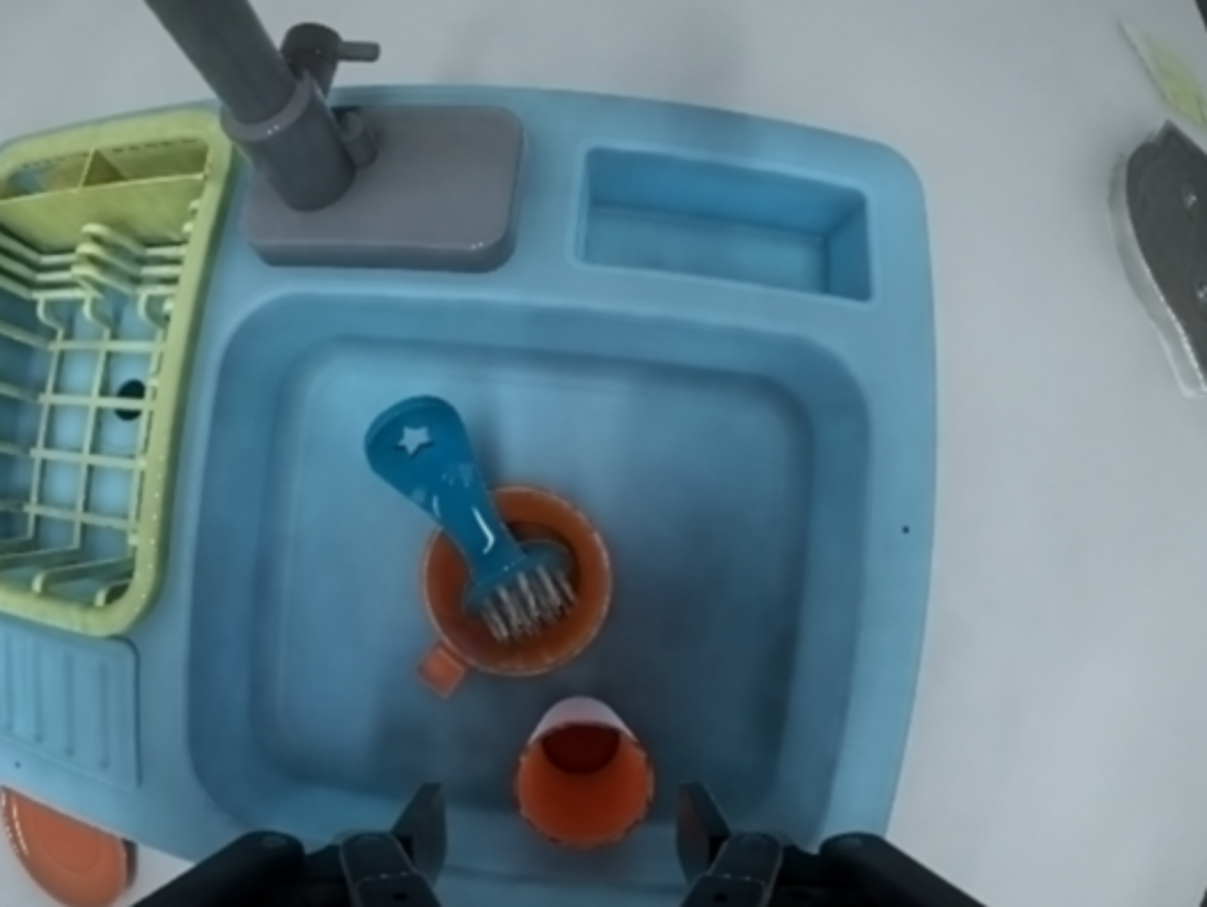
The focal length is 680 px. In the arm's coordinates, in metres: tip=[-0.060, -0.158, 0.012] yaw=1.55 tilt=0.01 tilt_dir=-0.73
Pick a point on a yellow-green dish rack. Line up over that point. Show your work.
Yellow-green dish rack: at (95, 182)
Going straight down, the gripper lands at: (564, 736)
Gap right in the image ≈ -0.178 m
Gap up in the image ≈ 0.203 m
Image right, in the arm's axes = (cos(yaw), sin(yaw)) = (cos(1.55), sin(1.55)) = (0.021, 1.000)
Image up, in the arm's axes = (-sin(yaw), cos(yaw)) = (-1.000, 0.021)
Move = gap right × image right + gap up × image up = -0.178 × (0.021, 1.000) + 0.203 × (-1.000, 0.021) = (-0.207, -0.174) m
New position = tip + move = (-0.060, -0.158) + (-0.207, -0.174) = (-0.267, -0.332) m
Length of the move = √((-0.207)² + (-0.174)²) = 0.270 m
Lined up already (within 0.02 m)? 0.270 ≥ 0.02, so no
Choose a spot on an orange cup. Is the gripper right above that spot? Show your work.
Orange cup: at (563, 761)
Going straight down, the gripper lands at: (564, 736)
Gap right in the image ≈ 0.000 m
Gap up in the image ≈ -0.009 m
Image right, in the arm's axes = (cos(yaw), sin(yaw)) = (cos(1.55), sin(1.55)) = (0.021, 1.000)
Image up, in the arm's axes = (-sin(yaw), cos(yaw)) = (-1.000, 0.021)
Move = gap right × image right + gap up × image up = 0.000 × (0.021, 1.000) + (-0.009) × (-1.000, 0.021) = (0.009, 0.000) m
New position = tip + move = (-0.060, -0.158) + (0.009, 0.000) = (-0.051, -0.158) m
Length of the move = √(0.009² + 0.000²) = 0.009 m
Lined up (within 0.02 m)? 0.009 < 0.02, so yes
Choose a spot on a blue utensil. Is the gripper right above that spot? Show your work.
Blue utensil: at (531, 575)
Going straight down, the gripper lands at: (564, 736)
Gap right in the image ≈ -0.010 m
Gap up in the image ≈ 0.062 m
Image right, in the arm's axes = (cos(yaw), sin(yaw)) = (cos(1.55), sin(1.55)) = (0.021, 1.000)
Image up, in the arm's axes = (-sin(yaw), cos(yaw)) = (-1.000, 0.021)
Move = gap right × image right + gap up × image up = -0.010 × (0.021, 1.000) + 0.062 × (-1.000, 0.021) = (-0.062, -0.009) m
New position = tip + move = (-0.060, -0.158) + (-0.062, -0.009) = (-0.122, -0.167) m
Length of the move = √((-0.062)² + (-0.009)²) = 0.063 m
Lined up (within 0.02 m)? 0.063 ≥ 0.02, so no
